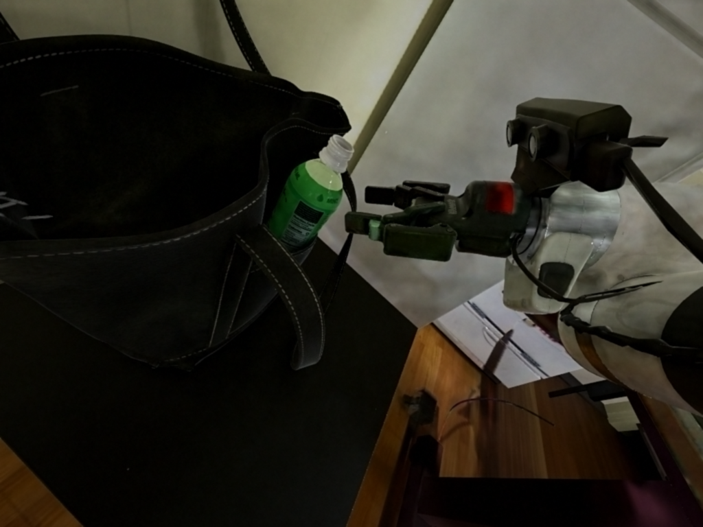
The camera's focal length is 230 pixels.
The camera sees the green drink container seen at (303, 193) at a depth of 243 millimetres.
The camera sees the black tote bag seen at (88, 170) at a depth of 209 millimetres.
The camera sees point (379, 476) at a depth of 766 millimetres.
